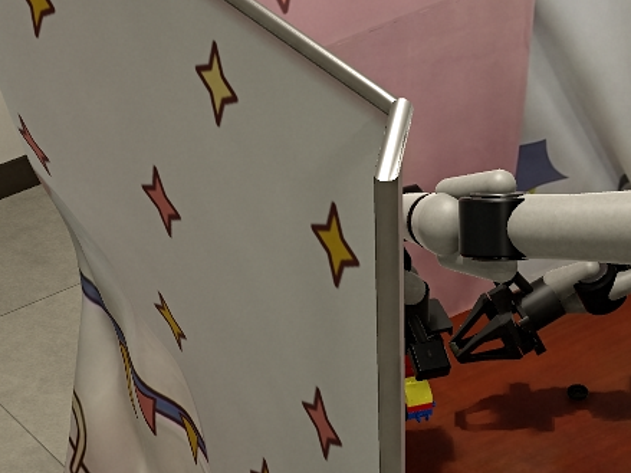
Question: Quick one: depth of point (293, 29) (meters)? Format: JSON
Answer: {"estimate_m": 1.77}

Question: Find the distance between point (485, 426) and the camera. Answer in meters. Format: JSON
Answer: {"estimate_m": 2.80}

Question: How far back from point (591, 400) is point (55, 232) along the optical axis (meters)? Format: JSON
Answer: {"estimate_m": 1.76}

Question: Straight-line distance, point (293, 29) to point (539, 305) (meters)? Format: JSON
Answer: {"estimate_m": 1.01}

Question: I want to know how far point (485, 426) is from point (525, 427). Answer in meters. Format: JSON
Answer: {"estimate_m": 0.05}

